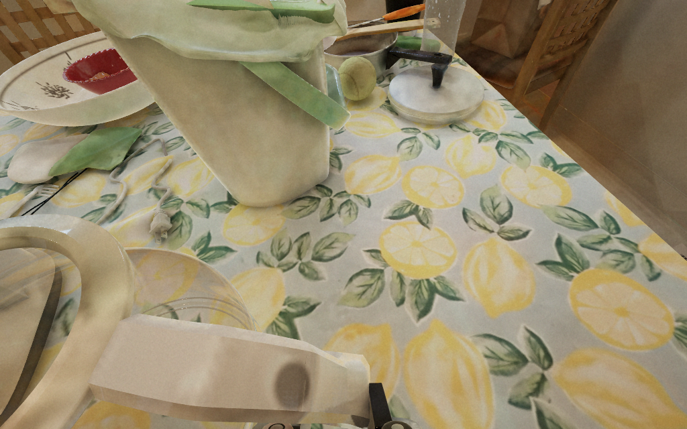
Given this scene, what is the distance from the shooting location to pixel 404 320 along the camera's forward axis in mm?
265

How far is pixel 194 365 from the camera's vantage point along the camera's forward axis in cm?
7.2

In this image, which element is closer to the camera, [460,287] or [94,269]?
[94,269]

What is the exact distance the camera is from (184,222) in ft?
1.183

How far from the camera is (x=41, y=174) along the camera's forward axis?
16.29 inches

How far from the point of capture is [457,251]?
305mm

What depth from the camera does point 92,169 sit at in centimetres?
44.3

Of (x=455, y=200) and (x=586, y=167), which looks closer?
(x=455, y=200)

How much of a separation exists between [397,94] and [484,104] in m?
0.143

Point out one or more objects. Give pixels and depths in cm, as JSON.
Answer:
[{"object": "tennis ball", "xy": [353, 78], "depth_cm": 44.9}, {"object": "round saucepan lid", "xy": [434, 91], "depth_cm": 45.3}, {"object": "bin liner bag", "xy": [266, 35], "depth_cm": 19.3}, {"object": "chair", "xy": [532, 70], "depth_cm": 102.8}, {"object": "wooden spatula", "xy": [414, 23], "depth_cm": 52.7}]

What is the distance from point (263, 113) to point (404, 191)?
0.195m

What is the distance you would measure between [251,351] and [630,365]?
0.310 meters

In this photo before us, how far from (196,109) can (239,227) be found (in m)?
0.150

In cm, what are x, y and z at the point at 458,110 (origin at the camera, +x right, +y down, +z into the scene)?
(17.1, -15.4, 41.9)

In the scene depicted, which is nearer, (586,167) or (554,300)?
(554,300)

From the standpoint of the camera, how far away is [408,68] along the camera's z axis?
1.815ft

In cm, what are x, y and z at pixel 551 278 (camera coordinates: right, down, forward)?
(20.5, 6.3, 27.8)

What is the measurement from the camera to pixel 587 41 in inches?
43.54
